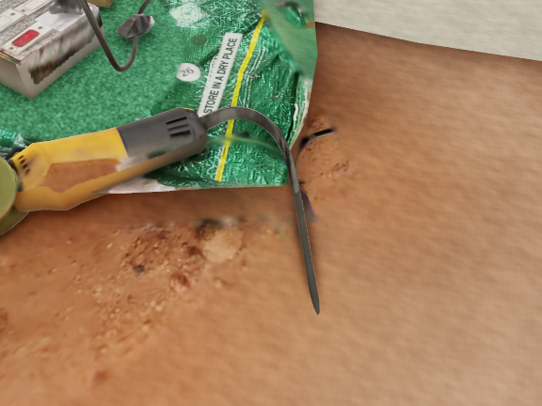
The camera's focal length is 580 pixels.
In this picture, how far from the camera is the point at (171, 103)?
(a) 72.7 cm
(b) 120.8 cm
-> (a)
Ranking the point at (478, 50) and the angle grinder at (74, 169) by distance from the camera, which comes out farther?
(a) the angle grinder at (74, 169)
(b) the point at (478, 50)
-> (b)
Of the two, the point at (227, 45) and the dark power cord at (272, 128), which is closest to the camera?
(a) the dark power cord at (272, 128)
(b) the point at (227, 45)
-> (a)
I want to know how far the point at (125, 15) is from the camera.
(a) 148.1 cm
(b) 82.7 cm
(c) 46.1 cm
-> (b)
